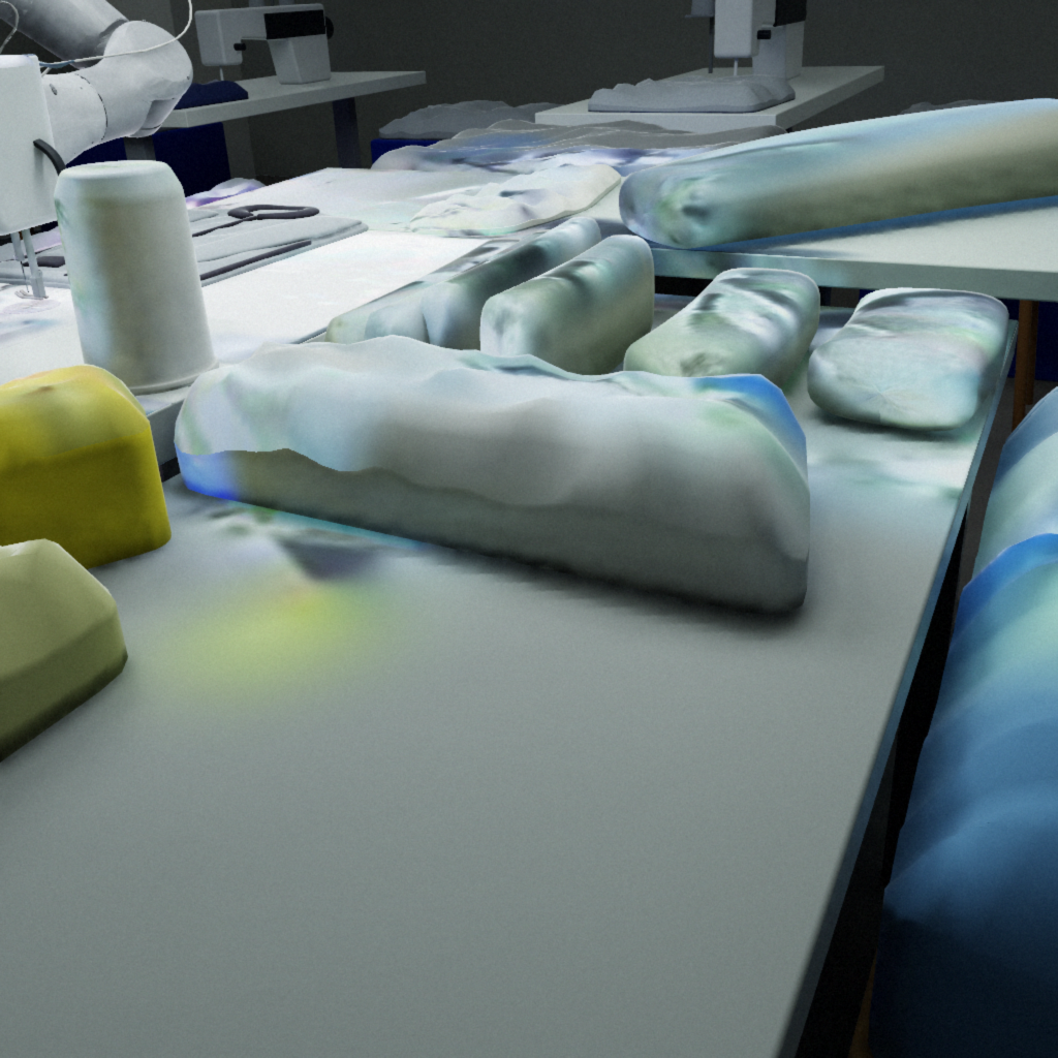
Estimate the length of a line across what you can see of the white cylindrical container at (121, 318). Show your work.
Real size ≈ 16.4 cm
Opposite edges: (109, 161), (158, 393)
Size in pixels = √((158 - 109)² + (393 - 161)²) = 237 px
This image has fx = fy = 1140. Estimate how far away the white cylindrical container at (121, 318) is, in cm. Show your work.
Depth = focal length × real size / size in pixels = 1140 × 16.4 / 237 = 78.9 cm
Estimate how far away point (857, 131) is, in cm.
128.1
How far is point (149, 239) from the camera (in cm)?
79.8
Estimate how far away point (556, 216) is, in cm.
136.3
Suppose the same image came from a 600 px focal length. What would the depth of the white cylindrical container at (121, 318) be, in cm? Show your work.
Depth = focal length × real size / size in pixels = 600 × 16.4 / 237 = 41.5 cm
